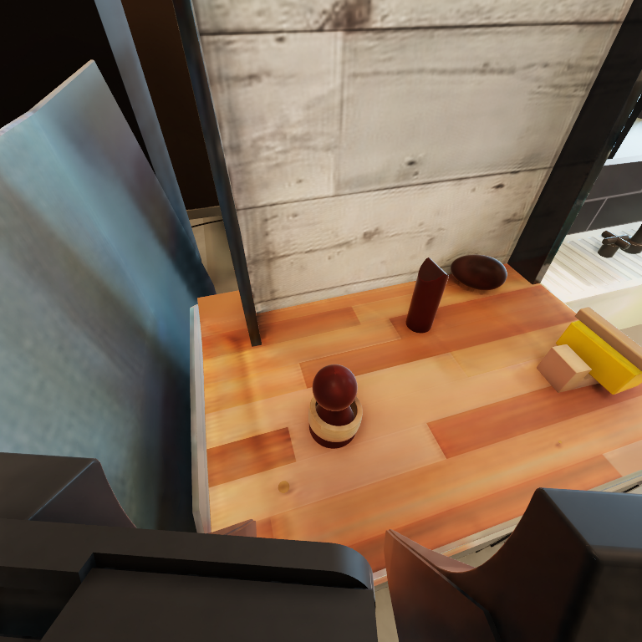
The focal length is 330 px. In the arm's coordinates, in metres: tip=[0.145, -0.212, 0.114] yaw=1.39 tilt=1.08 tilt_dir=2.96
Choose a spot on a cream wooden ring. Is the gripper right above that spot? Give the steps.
Cream wooden ring: at (324, 430)
Going straight down, the gripper lands at: (320, 567)
Offset right in the picture: about -0.002 m
Offset up in the picture: about 0.077 m
Picture right, in the arm's axes = (cos(yaw), sin(yaw)) = (cos(1.39), sin(1.39)) = (0.180, 0.984)
Picture up, in the arm's axes = (-sin(yaw), cos(yaw)) = (-0.984, 0.180)
Move = offset right * picture right + offset up * picture up = -0.002 * (0.180, 0.984) + 0.077 * (-0.984, 0.180) = (-0.076, 0.012) m
New position = tip + move = (0.145, -0.212) + (-0.076, 0.012) = (0.069, -0.200) m
Distance to move = sqrt((-0.076)^2 + 0.012^2) = 0.077 m
Lined up (within 0.02 m)? 0.077 >= 0.02, so no
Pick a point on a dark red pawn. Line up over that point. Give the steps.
Dark red pawn: at (331, 378)
Going straight down, the gripper lands at: (320, 567)
Offset right in the picture: about 0.001 m
Offset up in the picture: about 0.090 m
Picture right, in the arm's axes = (cos(yaw), sin(yaw)) = (cos(1.39), sin(1.39)) = (0.180, 0.984)
Picture up, in the arm's axes = (-sin(yaw), cos(yaw)) = (-0.984, 0.180)
Move = offset right * picture right + offset up * picture up = 0.001 * (0.180, 0.984) + 0.090 * (-0.984, 0.180) = (-0.088, 0.017) m
New position = tip + move = (0.145, -0.212) + (-0.088, 0.017) = (0.057, -0.195) m
Distance to move = sqrt((-0.088)^2 + 0.017^2) = 0.090 m
Lined up to begin with (within 0.02 m)? 0.090 >= 0.02, so no
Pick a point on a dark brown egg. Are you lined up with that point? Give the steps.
Dark brown egg: at (461, 267)
Going straight down, the gripper lands at: (320, 567)
Offset right in the picture: about 0.142 m
Offset up in the picture: about 0.279 m
Picture right, in the arm's axes = (cos(yaw), sin(yaw)) = (cos(1.39), sin(1.39)) = (0.180, 0.984)
Picture up, in the arm's axes = (-sin(yaw), cos(yaw)) = (-0.984, 0.180)
Move = offset right * picture right + offset up * picture up = 0.142 * (0.180, 0.984) + 0.279 * (-0.984, 0.180) = (-0.249, 0.190) m
New position = tip + move = (0.145, -0.212) + (-0.249, 0.190) = (-0.104, -0.022) m
Distance to move = sqrt((-0.249)^2 + 0.190^2) = 0.313 m
Lined up (within 0.02 m)? 0.313 >= 0.02, so no
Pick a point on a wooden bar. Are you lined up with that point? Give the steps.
Wooden bar: at (630, 354)
Going straight down, the gripper lands at: (320, 567)
Offset right in the picture: about 0.231 m
Offset up in the picture: about 0.141 m
Picture right, in the arm's axes = (cos(yaw), sin(yaw)) = (cos(1.39), sin(1.39)) = (0.180, 0.984)
Picture up, in the arm's axes = (-sin(yaw), cos(yaw)) = (-0.984, 0.180)
Move = offset right * picture right + offset up * picture up = 0.231 * (0.180, 0.984) + 0.141 * (-0.984, 0.180) = (-0.097, 0.253) m
New position = tip + move = (0.145, -0.212) + (-0.097, 0.253) = (0.048, 0.041) m
Distance to move = sqrt((-0.097)^2 + 0.253^2) = 0.271 m
Lined up (within 0.02 m)? 0.271 >= 0.02, so no
